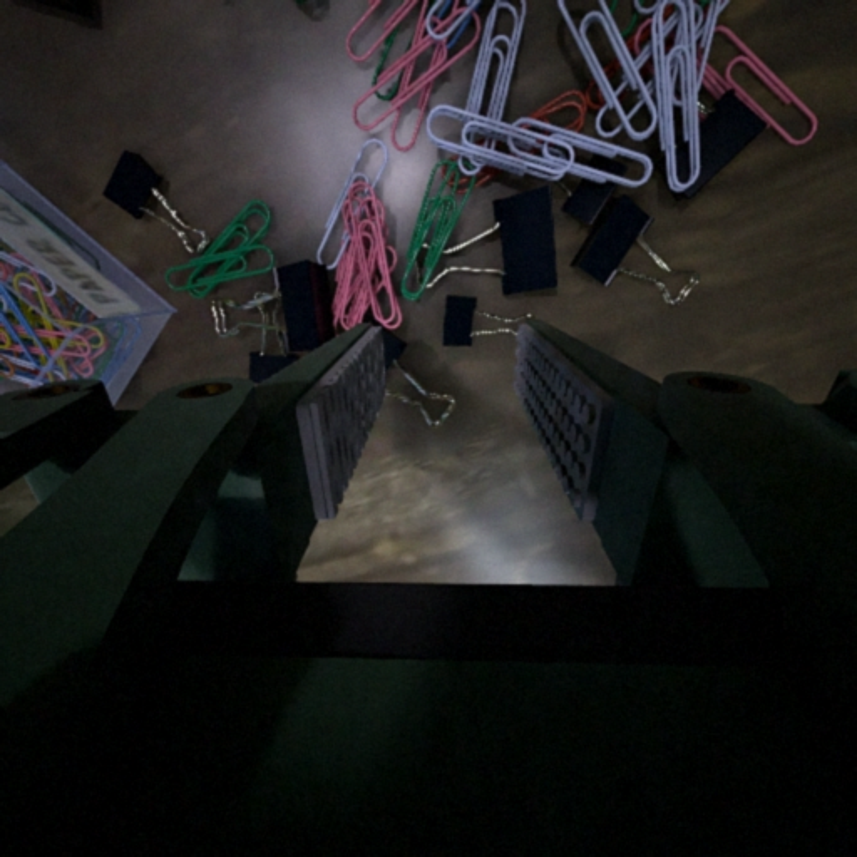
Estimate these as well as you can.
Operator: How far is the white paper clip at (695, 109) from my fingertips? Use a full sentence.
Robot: The separation between the fingertips and the white paper clip at (695, 109) measures 103 millimeters.
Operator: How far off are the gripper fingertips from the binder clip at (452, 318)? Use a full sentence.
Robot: Right now, the binder clip at (452, 318) is 36 millimeters from the gripper tips.
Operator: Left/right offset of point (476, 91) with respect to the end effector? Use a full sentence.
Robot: The lateral move that lines the hand up with point (476, 91) is 7 millimeters right.
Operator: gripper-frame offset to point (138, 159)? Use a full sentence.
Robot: Along the gripper's own axes, point (138, 159) is offset from the fingertips by 115 millimeters left, 62 millimeters up and 46 millimeters forward.
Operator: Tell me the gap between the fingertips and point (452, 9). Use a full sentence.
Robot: From the end effector fingertips to point (452, 9) it is 108 millimeters.
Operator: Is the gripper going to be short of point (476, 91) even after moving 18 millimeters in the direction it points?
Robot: Yes.
